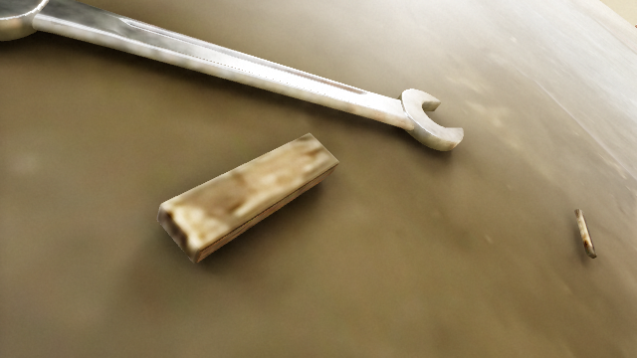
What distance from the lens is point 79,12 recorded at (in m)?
0.11

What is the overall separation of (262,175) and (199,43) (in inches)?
2.43

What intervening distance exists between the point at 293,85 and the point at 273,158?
0.142 feet

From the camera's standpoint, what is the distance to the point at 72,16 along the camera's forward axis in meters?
0.11

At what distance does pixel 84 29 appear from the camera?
111 millimetres

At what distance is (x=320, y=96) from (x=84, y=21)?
0.266 feet

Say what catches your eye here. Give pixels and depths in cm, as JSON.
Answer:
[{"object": "small splinter", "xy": [584, 228], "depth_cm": 18.1}, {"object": "silver open end wrench", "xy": [108, 27], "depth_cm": 11.6}, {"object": "brown wooden block", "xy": [204, 212], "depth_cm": 8.8}]

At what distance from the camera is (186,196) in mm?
89

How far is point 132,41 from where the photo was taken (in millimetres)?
117

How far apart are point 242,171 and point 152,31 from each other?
0.07 meters

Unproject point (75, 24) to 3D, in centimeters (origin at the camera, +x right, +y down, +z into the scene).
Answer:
(-7.3, -4.6, 11.1)

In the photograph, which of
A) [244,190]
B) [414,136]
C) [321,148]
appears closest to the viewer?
[244,190]

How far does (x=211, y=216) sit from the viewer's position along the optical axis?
8.9cm

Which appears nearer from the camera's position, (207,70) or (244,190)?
(244,190)

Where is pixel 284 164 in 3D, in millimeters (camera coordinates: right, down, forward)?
(-10, -4, 110)

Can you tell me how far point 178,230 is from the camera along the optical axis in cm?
8.4

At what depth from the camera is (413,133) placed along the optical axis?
0.17m

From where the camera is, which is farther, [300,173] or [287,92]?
[287,92]
